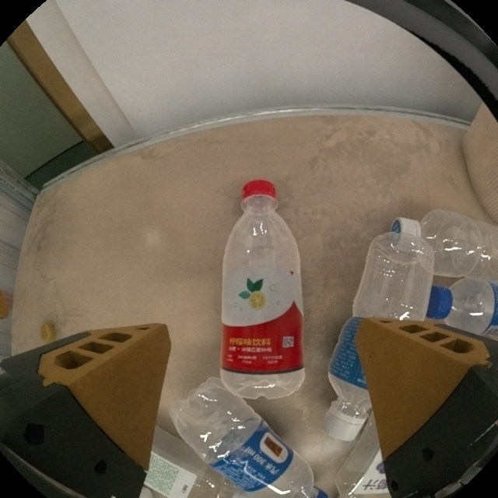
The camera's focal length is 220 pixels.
The clear plastic bottle at pixel column 250, row 334 less wide than 0.029 metres? No
